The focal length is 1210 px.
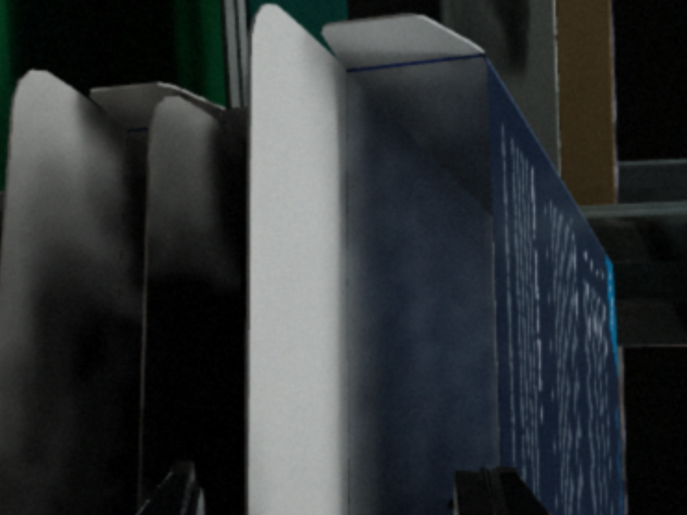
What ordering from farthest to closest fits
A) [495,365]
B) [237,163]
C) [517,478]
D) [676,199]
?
[676,199] > [495,365] > [237,163] > [517,478]

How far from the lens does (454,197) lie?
19.0 cm

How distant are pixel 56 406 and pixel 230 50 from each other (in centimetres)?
62.4

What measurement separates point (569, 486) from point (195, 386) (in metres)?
0.07

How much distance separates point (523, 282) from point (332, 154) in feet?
0.10

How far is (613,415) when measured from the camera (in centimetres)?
26.1

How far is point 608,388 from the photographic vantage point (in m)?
0.25

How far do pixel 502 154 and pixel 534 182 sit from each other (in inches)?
0.98

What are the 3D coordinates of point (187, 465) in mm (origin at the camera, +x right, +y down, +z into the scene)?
(-13, 18, 102)

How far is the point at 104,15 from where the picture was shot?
0.57m

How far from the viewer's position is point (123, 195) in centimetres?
15.3

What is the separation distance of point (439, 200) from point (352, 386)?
0.177 feet

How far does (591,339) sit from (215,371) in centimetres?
10.4

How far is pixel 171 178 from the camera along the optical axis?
0.13 metres

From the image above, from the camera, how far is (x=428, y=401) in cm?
16.6

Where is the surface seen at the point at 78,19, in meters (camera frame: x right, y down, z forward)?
(-0.118, -0.106, 0.538)

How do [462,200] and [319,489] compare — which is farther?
[462,200]

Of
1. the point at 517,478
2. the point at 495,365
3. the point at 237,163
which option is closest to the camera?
the point at 517,478

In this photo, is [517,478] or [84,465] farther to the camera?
[84,465]

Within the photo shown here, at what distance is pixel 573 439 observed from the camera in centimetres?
18.6

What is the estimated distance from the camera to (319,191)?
125 mm

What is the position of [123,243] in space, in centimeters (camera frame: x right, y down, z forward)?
(-2.8, -0.2, 15.2)
